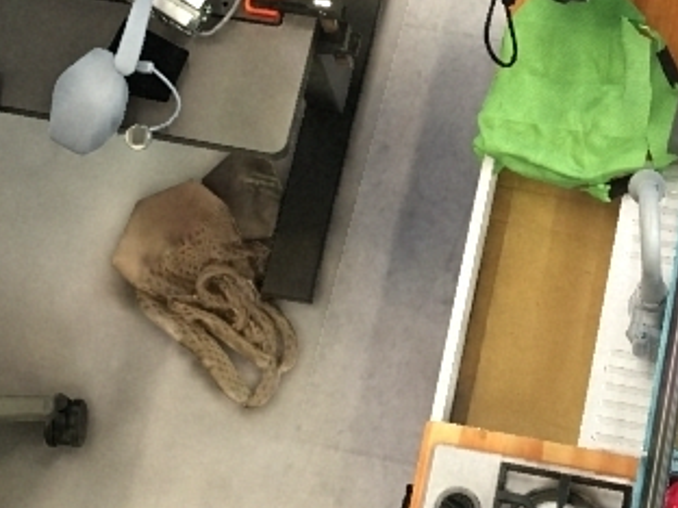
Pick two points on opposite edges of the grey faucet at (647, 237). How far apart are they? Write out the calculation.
Physical size: about 14.1 cm
Opposite edges: (647, 169), (647, 303)
Size in pixels = 303 - 169 = 134 px
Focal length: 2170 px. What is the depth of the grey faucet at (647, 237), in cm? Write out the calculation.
Distance from the camera = focal length * physical size / size in pixels = 2170 * 14.1 / 134 = 228.3 cm
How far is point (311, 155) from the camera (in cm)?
299.2
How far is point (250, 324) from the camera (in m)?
2.94
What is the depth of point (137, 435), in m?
2.93
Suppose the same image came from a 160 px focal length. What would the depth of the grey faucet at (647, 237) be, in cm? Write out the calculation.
Distance from the camera = focal length * physical size / size in pixels = 160 * 14.1 / 134 = 16.8 cm
